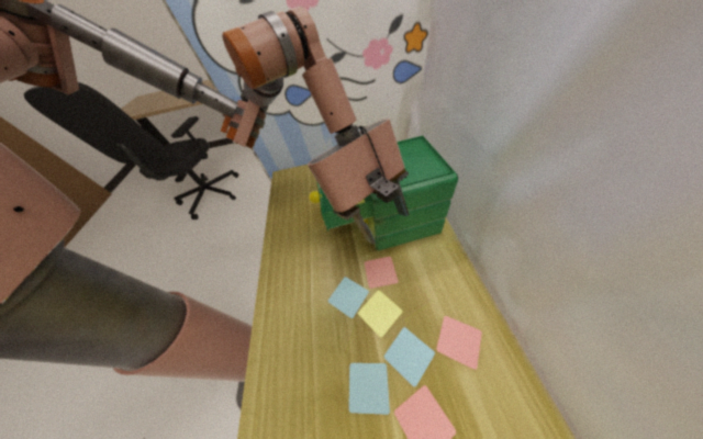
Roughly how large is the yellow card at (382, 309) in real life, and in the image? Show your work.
Actual size ≈ 7.8 cm
Edge pixels: (369, 325), (391, 300)
Size in pixels = √((391 − 369)² + (325 − 300)²) = 33 px
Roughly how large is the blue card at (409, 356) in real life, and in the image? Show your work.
Actual size ≈ 7.8 cm
Edge pixels: (397, 371), (422, 341)
Size in pixels = √((422 − 397)² + (371 − 341)²) = 39 px
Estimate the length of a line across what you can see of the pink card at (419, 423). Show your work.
Actual size ≈ 7.6 cm
Edge pixels: (405, 433), (441, 409)
Size in pixels = √((441 − 405)² + (433 − 409)²) = 43 px
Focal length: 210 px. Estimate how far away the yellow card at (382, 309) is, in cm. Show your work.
Distance from the camera = focal length × actual size ÷ size in pixels = 210 × 7.8 ÷ 33 = 49.6 cm
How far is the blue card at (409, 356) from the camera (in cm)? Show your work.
Distance from the camera = focal length × actual size ÷ size in pixels = 210 × 7.8 ÷ 39 = 42.0 cm
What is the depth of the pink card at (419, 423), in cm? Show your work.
Distance from the camera = focal length × actual size ÷ size in pixels = 210 × 7.6 ÷ 43 = 37.1 cm
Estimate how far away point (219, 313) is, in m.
0.628
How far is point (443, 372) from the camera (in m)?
0.418
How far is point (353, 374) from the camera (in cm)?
43.7
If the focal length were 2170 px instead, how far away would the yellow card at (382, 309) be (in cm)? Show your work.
Distance from the camera = focal length × actual size ÷ size in pixels = 2170 × 7.8 ÷ 33 = 512.9 cm
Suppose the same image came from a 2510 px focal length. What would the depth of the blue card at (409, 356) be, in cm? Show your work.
Distance from the camera = focal length × actual size ÷ size in pixels = 2510 × 7.8 ÷ 39 = 502.0 cm
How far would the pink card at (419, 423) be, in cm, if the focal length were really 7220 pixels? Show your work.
Distance from the camera = focal length × actual size ÷ size in pixels = 7220 × 7.6 ÷ 43 = 1276.1 cm
